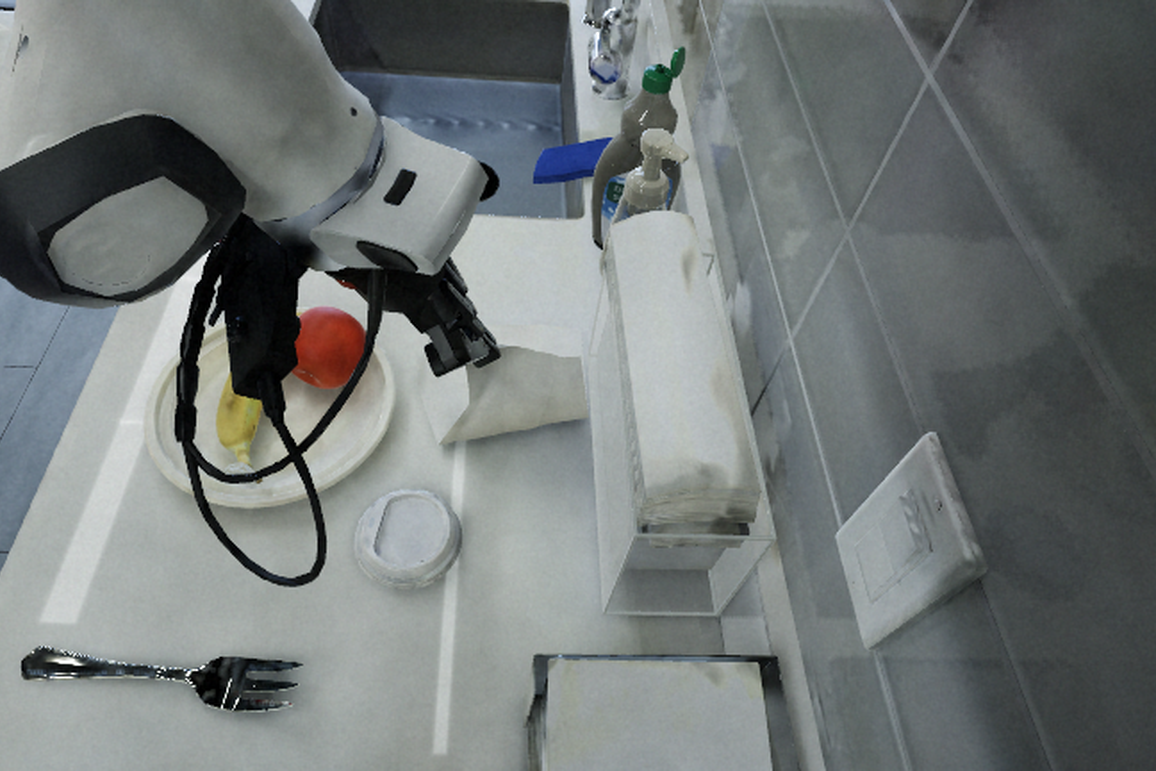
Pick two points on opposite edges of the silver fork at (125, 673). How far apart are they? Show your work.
Physical size ≈ 20.7 cm
Edges: (21, 665), (291, 688)
Size in pixels = √((291 - 21)² + (688 - 665)²) = 271 px
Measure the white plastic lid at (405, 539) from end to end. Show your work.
Physical size ≈ 9.0 cm
Edges: (355, 539), (462, 539)
Size in pixels = 462 - 355 = 107 px
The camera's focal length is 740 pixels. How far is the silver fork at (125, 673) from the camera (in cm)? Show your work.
Distance = focal length × physical size / size in pixels = 740 × 20.7 / 271 = 56.5 cm
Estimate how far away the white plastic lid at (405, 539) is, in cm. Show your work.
Distance = focal length × physical size / size in pixels = 740 × 9.0 / 107 = 62.2 cm
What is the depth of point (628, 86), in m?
1.074
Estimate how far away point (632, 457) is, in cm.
53.0
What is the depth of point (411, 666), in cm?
57.9
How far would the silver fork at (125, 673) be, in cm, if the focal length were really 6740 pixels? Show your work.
Distance = focal length × physical size / size in pixels = 6740 × 20.7 / 271 = 514.8 cm
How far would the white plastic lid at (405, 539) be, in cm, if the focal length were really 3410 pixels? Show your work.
Distance = focal length × physical size / size in pixels = 3410 × 9.0 / 107 = 286.8 cm
